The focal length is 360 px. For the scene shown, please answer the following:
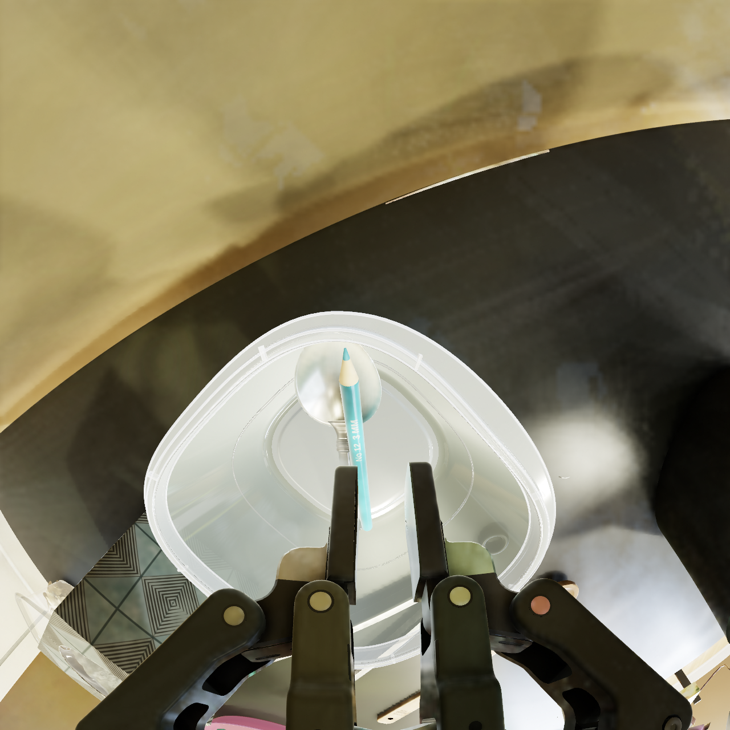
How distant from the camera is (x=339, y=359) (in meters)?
0.142

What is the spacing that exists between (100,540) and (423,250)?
0.369m

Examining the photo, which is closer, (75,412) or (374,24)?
(374,24)

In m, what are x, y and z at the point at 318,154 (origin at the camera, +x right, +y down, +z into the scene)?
(-0.020, -0.089, 0.135)

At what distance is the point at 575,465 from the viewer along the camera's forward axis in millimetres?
218

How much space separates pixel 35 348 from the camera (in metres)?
0.166

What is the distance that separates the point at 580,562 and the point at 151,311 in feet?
1.360

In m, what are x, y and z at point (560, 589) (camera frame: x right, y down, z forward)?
(0.045, 0.051, 0.063)

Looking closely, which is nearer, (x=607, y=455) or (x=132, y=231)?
(x=132, y=231)

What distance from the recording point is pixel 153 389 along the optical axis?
0.218m

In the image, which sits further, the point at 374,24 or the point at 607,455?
the point at 607,455

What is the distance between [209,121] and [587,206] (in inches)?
8.47

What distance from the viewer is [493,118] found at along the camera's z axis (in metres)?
0.152

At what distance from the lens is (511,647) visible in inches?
2.53

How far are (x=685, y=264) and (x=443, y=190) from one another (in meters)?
0.194

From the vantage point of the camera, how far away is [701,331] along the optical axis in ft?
0.641

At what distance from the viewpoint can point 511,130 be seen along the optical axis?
0.179 meters

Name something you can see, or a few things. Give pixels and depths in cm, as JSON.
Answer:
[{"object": "wooden spoon", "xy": [402, 712], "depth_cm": 27.8}]
